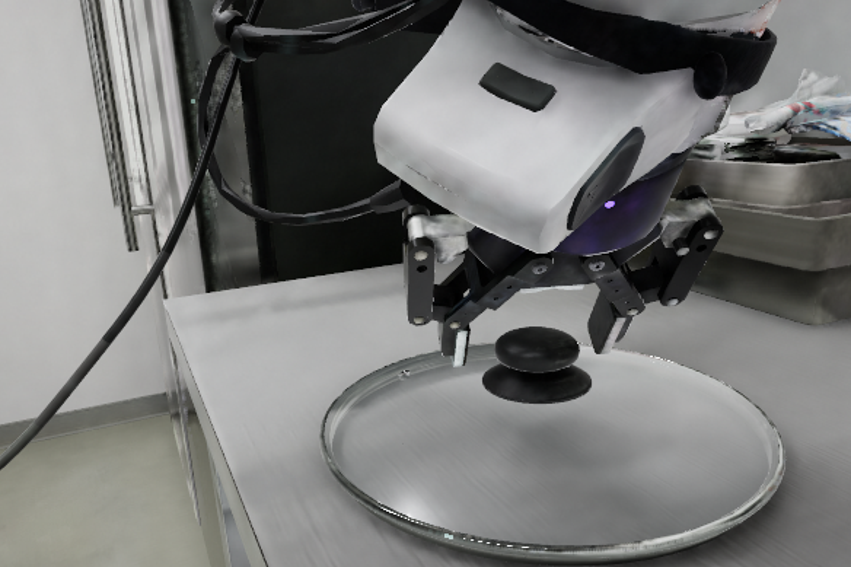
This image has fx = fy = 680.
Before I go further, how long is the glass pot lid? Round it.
Roughly 23 centimetres at its longest.
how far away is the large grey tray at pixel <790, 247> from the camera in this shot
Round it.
The large grey tray at pixel <790, 247> sits about 51 centimetres away.
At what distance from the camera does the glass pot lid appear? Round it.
Depth: 32 centimetres.
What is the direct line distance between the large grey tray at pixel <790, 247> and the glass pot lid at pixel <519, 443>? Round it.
About 33 centimetres.
